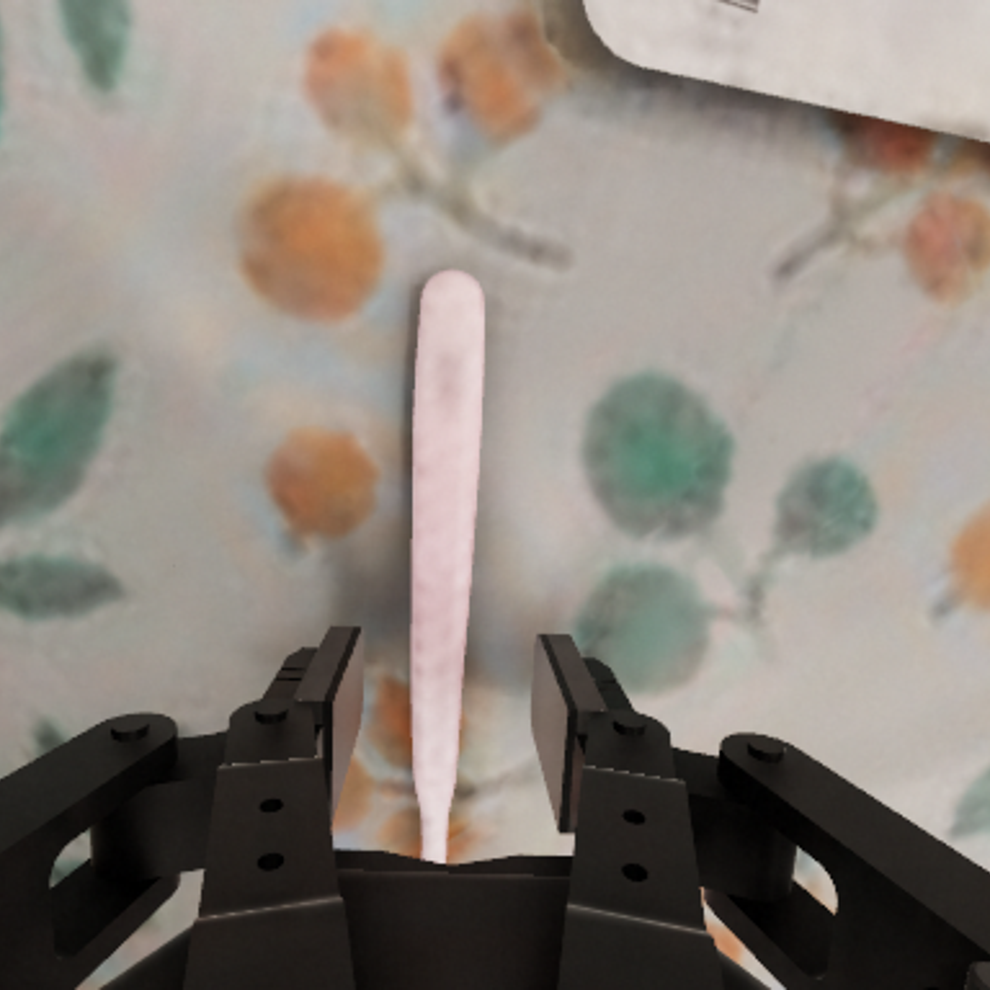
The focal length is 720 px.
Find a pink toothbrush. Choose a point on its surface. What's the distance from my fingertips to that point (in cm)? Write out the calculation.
Where the fingertips would meet: pixel (448, 685), depth ≈ 14.7 cm
Pink toothbrush: pixel (442, 638), depth ≈ 15.1 cm
Forward = object depth − fingertip depth = 15.1 − 14.7 = 0.4 cm
Right of the fingertips ≈ -0.1 cm
Down from the fingertips ≈ -0.9 cm
Distance = √(forward² + right² + down²) = √(0.4² + (-0.1)² + (-0.9)²) = 1.0 cm
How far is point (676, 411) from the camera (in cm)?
15.2
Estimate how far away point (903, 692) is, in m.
0.17
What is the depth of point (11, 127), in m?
0.14
